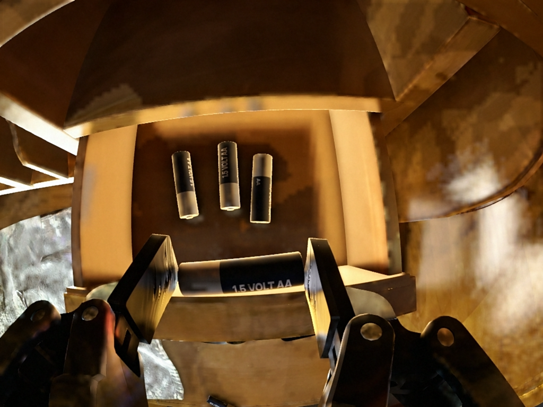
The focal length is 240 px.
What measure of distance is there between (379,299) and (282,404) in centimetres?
38.9

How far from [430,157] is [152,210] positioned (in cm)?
26.7

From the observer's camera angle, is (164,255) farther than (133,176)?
No

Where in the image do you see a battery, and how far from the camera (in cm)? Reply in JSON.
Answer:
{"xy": [292, 276], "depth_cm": 8.9}

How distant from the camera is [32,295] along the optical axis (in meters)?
0.30

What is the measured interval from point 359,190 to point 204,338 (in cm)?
12.5

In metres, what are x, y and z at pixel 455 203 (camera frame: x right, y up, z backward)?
(0.165, 0.000, -0.175)

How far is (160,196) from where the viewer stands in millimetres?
180

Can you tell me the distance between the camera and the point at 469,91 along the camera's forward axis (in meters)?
0.14

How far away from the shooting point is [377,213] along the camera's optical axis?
0.13m

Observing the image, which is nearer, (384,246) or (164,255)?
(164,255)

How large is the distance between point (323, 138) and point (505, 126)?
150mm

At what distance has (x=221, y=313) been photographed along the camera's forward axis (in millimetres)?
104

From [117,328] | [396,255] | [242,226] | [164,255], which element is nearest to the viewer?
[117,328]

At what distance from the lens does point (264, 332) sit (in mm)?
103

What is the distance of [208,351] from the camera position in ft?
1.03

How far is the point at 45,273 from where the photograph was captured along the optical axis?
30.8 centimetres

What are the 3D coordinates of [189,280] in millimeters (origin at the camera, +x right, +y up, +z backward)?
(-31, -30, -86)
